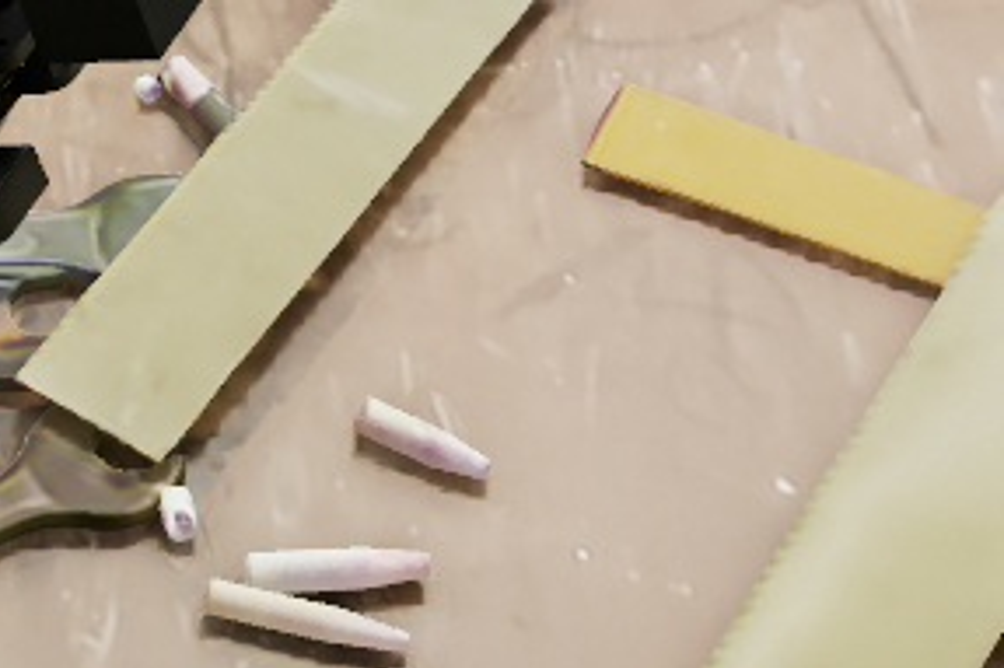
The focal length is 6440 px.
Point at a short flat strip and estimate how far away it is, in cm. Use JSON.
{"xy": [117, 358], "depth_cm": 141.2}
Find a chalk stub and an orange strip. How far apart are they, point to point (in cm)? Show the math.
Chalk stub: at (176, 78), depth ≈ 147.7 cm
Orange strip: at (715, 162), depth ≈ 147.2 cm
Offset in the image plane ≈ 12.5 cm
Depth offset = 147.7 − 147.2 = 0.5 cm
Straight-line distance = √(offset in the image plane² + depth offset²) = √(12.5² + 0.5²) = 12.5 cm
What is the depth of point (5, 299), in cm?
143.1
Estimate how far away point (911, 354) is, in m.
1.433
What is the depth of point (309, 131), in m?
1.464
